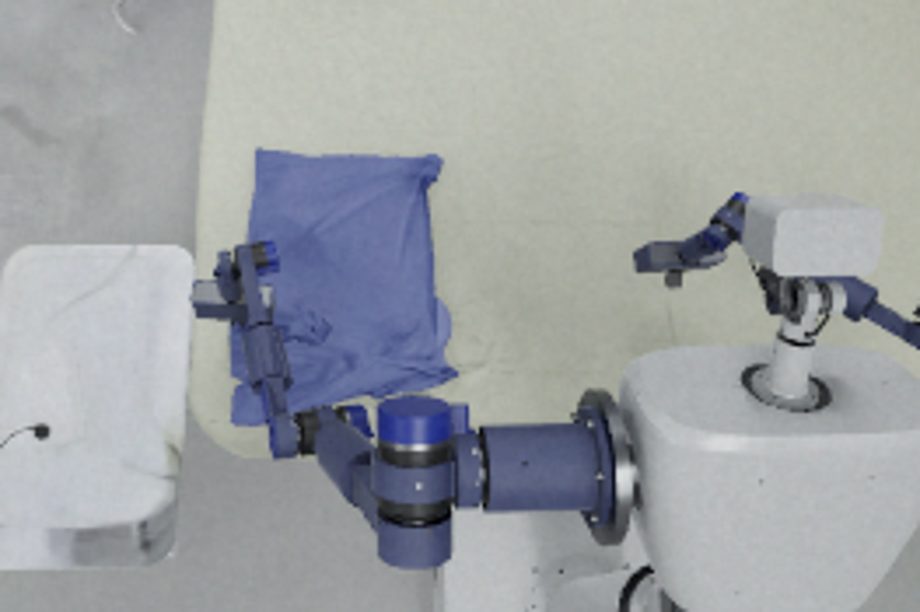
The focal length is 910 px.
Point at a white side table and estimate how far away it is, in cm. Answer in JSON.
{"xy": [124, 512], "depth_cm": 182.1}
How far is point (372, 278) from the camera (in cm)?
191.1
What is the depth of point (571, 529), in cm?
185.6
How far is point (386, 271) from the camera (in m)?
1.921
